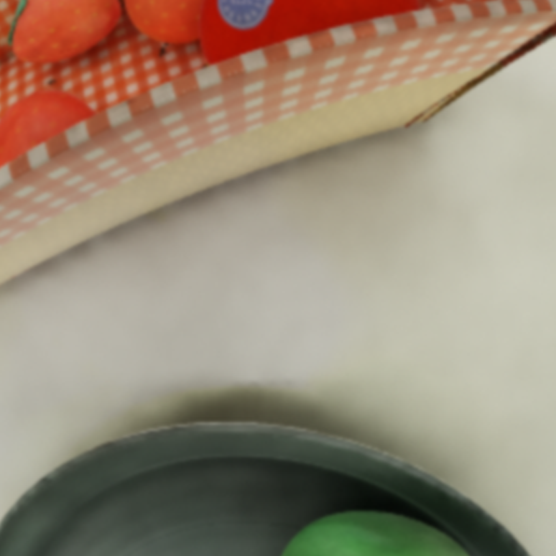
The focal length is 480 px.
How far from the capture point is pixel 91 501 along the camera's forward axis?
0.543 ft

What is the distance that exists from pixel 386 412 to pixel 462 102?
0.149 meters

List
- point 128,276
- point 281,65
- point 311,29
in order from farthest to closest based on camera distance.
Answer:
point 128,276 > point 311,29 > point 281,65

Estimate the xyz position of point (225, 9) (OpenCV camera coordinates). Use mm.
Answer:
(-22, -91, 147)

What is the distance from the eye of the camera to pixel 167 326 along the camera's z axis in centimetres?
19.1

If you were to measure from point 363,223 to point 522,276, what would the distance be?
0.072 m

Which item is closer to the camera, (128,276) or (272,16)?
(272,16)

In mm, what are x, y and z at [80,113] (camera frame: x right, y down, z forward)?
(-73, -60, 159)

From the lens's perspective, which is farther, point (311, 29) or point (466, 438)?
point (466, 438)

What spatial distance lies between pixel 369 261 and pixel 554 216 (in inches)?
3.56

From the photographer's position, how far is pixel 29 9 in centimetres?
17.4

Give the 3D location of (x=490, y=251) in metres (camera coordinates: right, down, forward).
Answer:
(0.089, -0.013, 0.188)

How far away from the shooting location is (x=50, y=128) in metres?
0.151

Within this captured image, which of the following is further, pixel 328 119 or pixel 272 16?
pixel 328 119

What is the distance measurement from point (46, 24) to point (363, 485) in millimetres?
232

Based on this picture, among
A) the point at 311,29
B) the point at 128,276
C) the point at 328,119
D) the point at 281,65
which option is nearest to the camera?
the point at 281,65

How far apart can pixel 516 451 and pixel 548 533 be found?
42 mm

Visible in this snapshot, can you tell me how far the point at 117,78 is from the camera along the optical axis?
0.703 feet

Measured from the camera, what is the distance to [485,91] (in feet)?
0.685

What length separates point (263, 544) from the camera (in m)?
0.161

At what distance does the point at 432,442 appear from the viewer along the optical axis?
0.561ft

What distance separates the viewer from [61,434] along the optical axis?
0.183 meters

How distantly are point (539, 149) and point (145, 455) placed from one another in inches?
8.48
